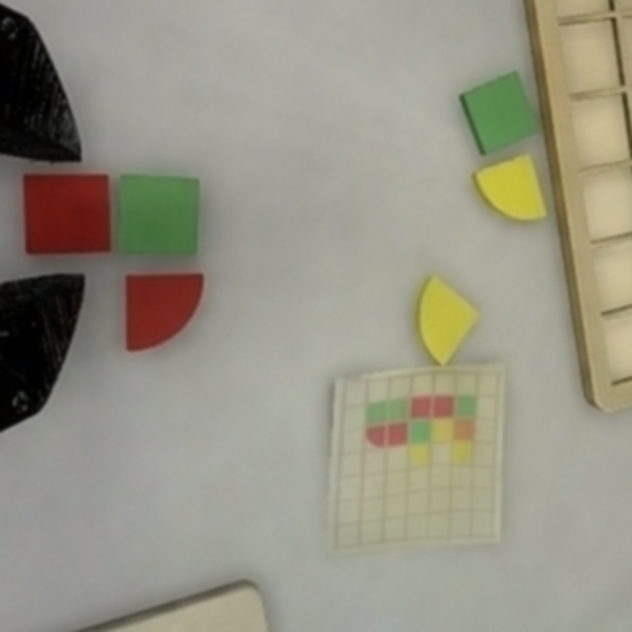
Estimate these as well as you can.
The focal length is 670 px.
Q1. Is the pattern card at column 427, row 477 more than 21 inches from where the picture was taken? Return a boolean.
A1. False

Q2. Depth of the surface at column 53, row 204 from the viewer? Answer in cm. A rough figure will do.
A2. The camera is 20 centimetres from the surface at column 53, row 204.

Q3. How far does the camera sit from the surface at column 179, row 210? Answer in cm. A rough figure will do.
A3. Around 21 centimetres.

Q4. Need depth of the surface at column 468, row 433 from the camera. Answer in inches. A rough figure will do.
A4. 10 inches, roughly.

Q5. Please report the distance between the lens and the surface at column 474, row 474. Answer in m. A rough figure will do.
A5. Approximately 0.26 metres.

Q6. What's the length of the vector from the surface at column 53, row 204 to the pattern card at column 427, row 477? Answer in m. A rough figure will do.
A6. ~0.16 metres

